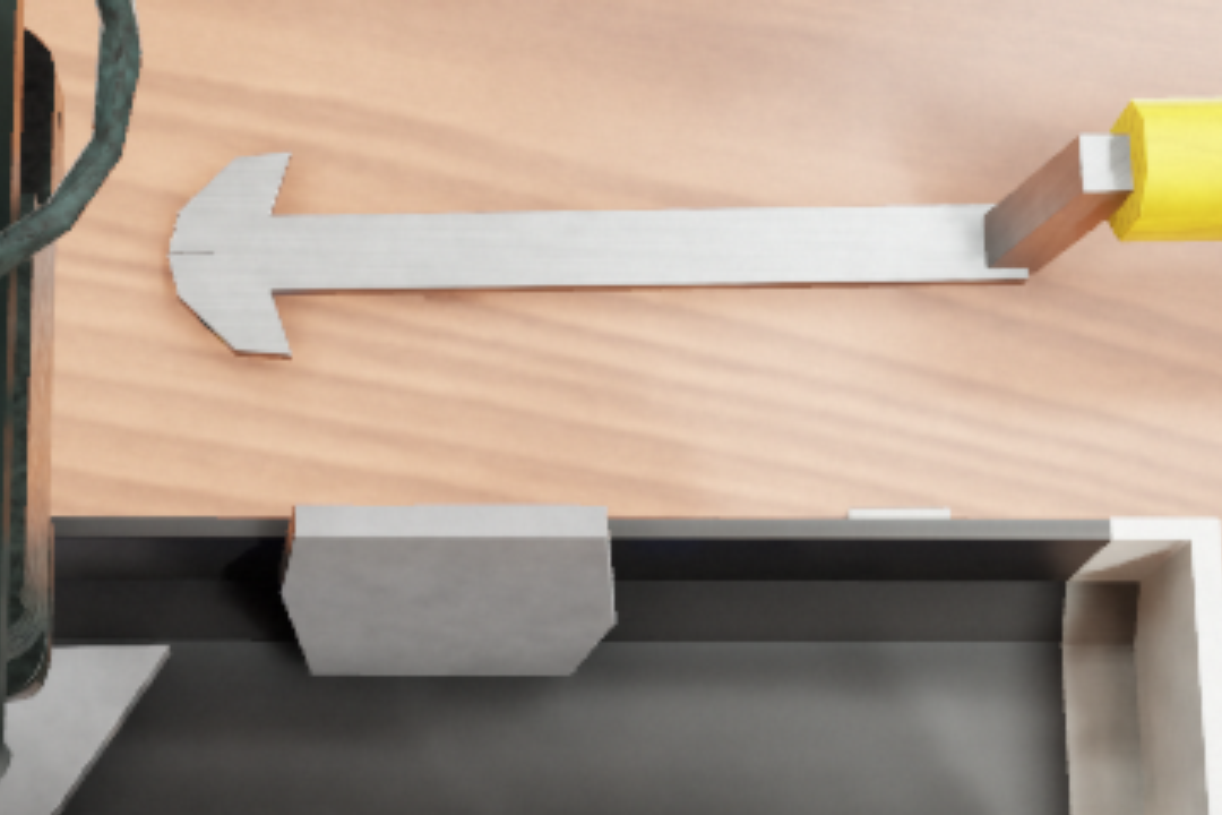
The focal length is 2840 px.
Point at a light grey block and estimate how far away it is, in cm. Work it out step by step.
Pixel: (412, 582)
Edges: (278, 590), (614, 590)
Span in the image = 614 - 278 = 336 px
Physical span ~ 4.4 cm
Depth = focal length * physical span / span in the image = 2840 * 4.4 / 336 = 37.2 cm
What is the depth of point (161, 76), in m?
0.512
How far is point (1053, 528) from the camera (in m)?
0.369
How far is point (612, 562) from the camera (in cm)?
38.4
